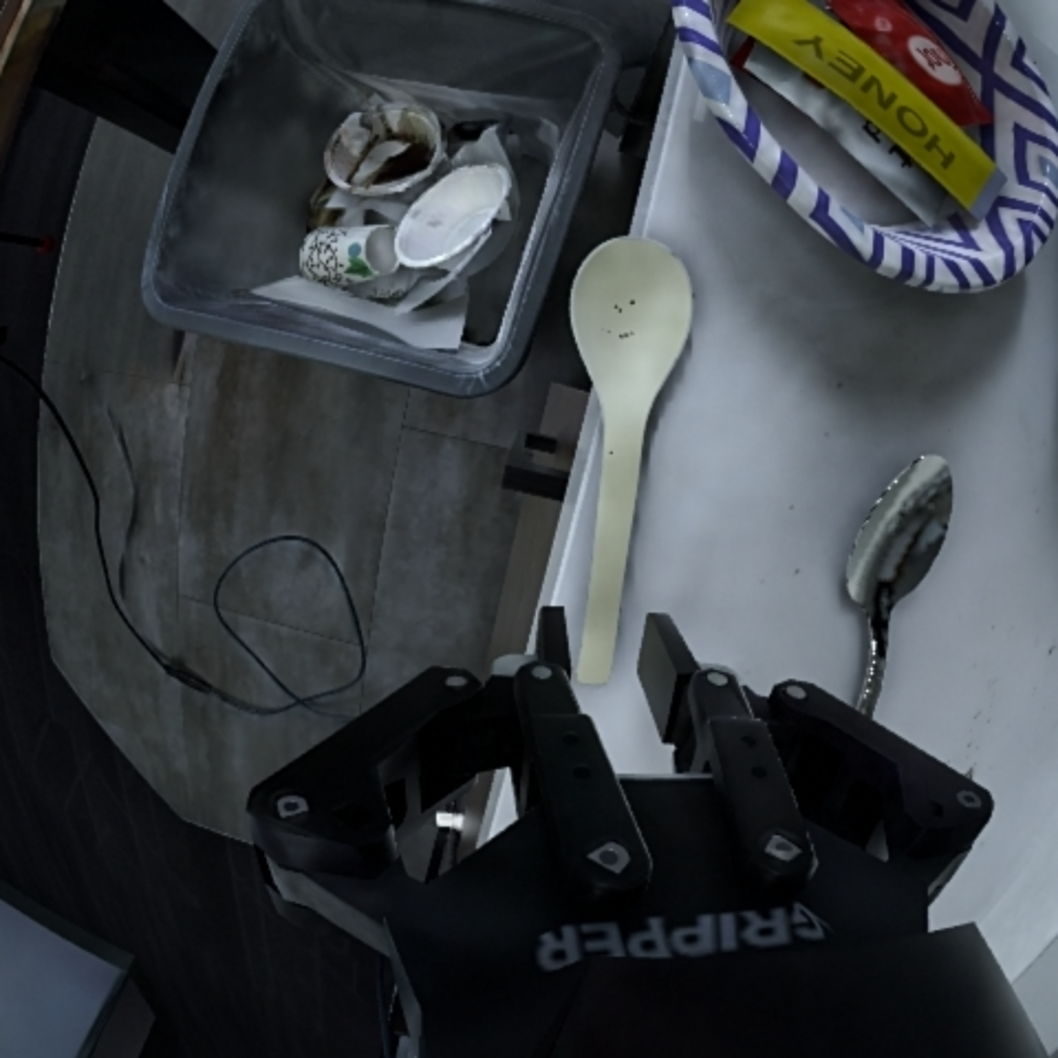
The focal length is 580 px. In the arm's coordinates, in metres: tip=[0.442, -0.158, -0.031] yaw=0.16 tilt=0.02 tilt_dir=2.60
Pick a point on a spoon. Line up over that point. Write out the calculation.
Spoon: pixel (640, 327)
Spot straight below the gripper: (593, 613)
Offset right in the image ≈ 0.004 m
Offset up in the image ≈ 0.093 m
Image right, in the arm's axes = (cos(yaw), sin(yaw)) = (cos(0.16), sin(0.16)) = (0.987, 0.159)
Image up, in the arm's axes = (-sin(yaw), cos(yaw)) = (-0.159, 0.987)
Move = offset right * image right + offset up * image up = 0.004 * (0.987, 0.159) + 0.093 * (-0.159, 0.987) = (-0.011, 0.092) m
New position = tip + move = (0.442, -0.158) + (-0.011, 0.092) = (0.431, -0.066) m
Length of the move = sqrt((-0.011)^2 + 0.092^2) = 0.093 m
Lined up already (within 0.02 m)? 0.093 >= 0.02, so no
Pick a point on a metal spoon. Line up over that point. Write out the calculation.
Metal spoon: pixel (918, 538)
Spot straight below the gripper: (593, 613)
Offset right in the image ≈ 0.118 m
Offset up in the image ≈ 0.037 m
Image right, in the arm's axes = (cos(yaw), sin(yaw)) = (cos(0.16), sin(0.16)) = (0.987, 0.159)
Image up, in the arm's axes = (-sin(yaw), cos(yaw)) = (-0.159, 0.987)
Move = offset right * image right + offset up * image up = 0.118 * (0.987, 0.159) + 0.037 * (-0.159, 0.987) = (0.111, 0.055) m
New position = tip + move = (0.442, -0.158) + (0.111, 0.055) = (0.553, -0.103) m
Length of the move = sqrt(0.111^2 + 0.055^2) = 0.124 m
Lined up already (within 0.02 m)? 0.124 >= 0.02, so no
